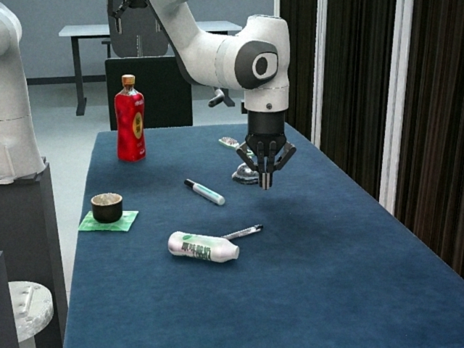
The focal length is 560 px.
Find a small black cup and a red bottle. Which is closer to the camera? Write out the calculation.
Small black cup: at (108, 210), depth ≈ 105.1 cm
Red bottle: at (130, 146), depth ≈ 142.4 cm
Compare the depths: 105.1 < 142.4
Closer to the camera: small black cup
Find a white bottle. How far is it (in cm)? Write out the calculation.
Location: (218, 246)
Edge pixels: (168, 241), (230, 251)
Size in pixels = √((230 − 168)² + (251 − 241)²) = 63 px
Physical size ≈ 10.9 cm
Depth = focal length × physical size / size in pixels = 560 × 10.9 / 63 = 96.9 cm
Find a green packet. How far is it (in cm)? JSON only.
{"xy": [122, 222], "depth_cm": 107.4}
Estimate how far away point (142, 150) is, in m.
1.45
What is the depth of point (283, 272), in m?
0.90
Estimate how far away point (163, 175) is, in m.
1.34
